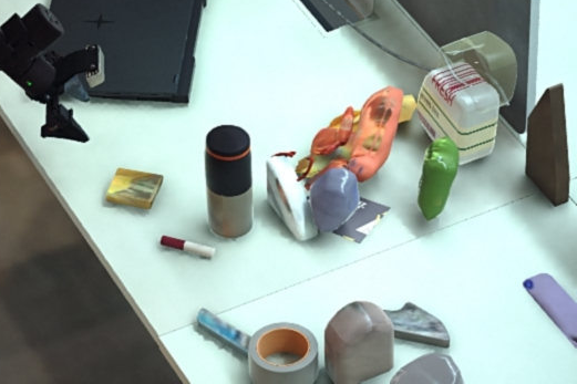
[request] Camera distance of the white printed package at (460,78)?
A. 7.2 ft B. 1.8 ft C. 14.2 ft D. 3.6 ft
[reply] C. 14.2 ft
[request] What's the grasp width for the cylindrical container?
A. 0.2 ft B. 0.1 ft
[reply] A. 0.2 ft
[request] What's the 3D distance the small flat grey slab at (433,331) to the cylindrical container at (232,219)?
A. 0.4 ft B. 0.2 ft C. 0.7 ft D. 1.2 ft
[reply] D. 1.2 ft
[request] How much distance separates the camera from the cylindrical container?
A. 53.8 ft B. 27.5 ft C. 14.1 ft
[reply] C. 14.1 ft
